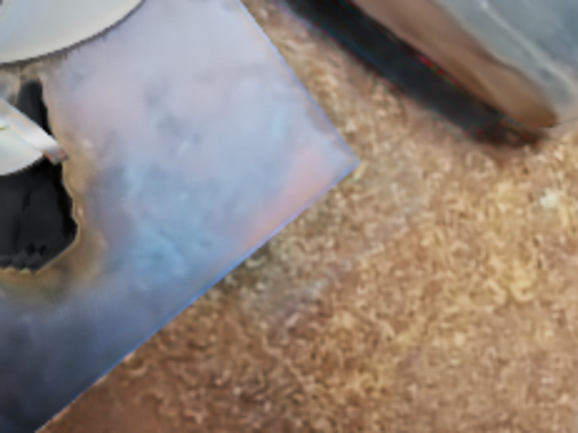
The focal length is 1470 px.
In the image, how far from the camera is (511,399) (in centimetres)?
46.7

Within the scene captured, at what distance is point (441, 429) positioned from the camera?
463mm

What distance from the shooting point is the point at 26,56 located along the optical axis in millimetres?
236

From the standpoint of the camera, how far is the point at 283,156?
0.807 ft

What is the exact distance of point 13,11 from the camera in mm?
236

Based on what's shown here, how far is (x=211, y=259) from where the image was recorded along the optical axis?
0.799 ft

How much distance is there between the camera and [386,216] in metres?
0.465

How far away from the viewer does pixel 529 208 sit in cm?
47.2

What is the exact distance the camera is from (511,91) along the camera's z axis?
347 millimetres
